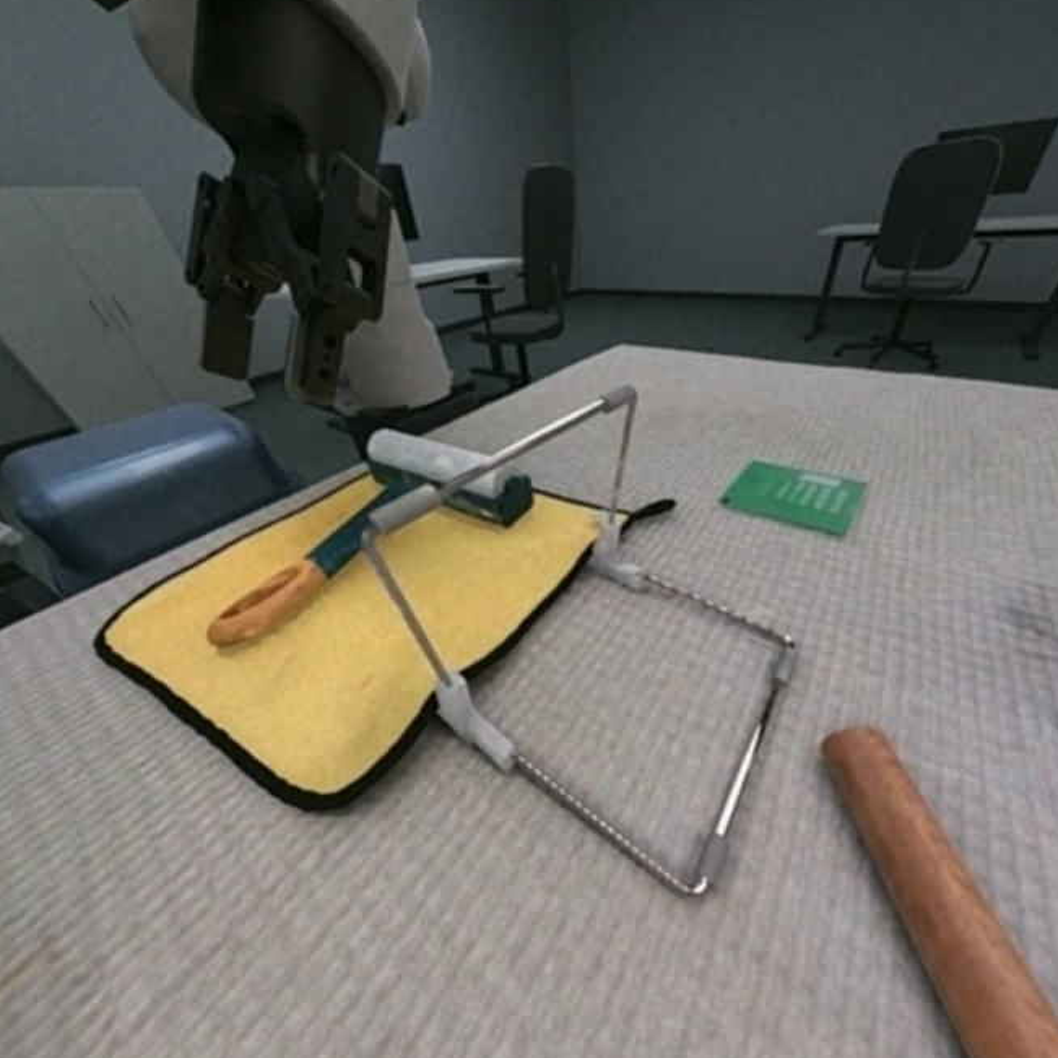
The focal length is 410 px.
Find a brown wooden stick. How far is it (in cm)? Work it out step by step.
Pixel: (969, 969)
Edge pixels: (936, 987), (1011, 941)
Apparent size = √((1011 - 936)² + (987 - 941)²) = 88 px
True size ≈ 2.6 cm
Depth = focal length × true size / apparent size = 410 × 2.6 / 88 = 12.1 cm
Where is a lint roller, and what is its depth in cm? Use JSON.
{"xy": [298, 581], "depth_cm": 27.6}
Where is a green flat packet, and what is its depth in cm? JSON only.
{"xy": [839, 504], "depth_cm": 34.0}
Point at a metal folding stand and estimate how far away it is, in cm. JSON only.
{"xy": [488, 737], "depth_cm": 19.4}
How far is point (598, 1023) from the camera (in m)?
0.133
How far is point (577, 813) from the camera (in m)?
0.180
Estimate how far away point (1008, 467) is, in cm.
37.6
